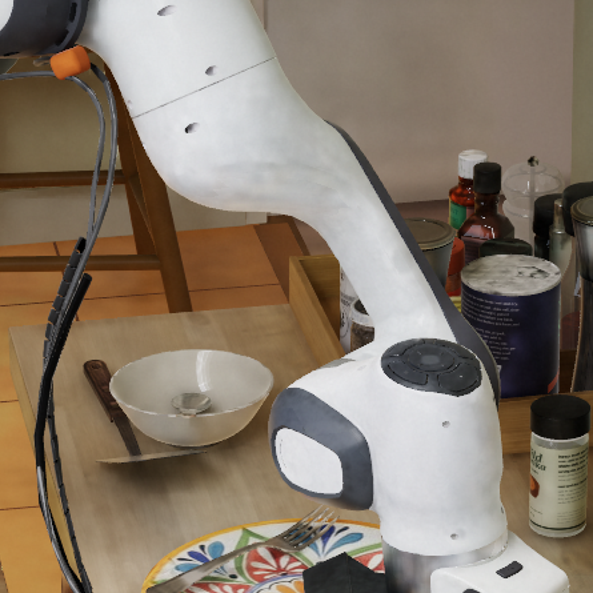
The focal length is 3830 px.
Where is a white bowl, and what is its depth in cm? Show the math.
Pixel: (137, 385)
Endpoints: (114, 399), (264, 399)
Span in pixels = 264 - 114 = 150 px
Real span ≈ 13.0 cm
Depth = focal length × real span / span in pixels = 3830 × 13.0 / 150 = 331.9 cm
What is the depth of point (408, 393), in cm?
258.7
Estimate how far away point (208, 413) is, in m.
3.292
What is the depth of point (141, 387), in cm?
339.9
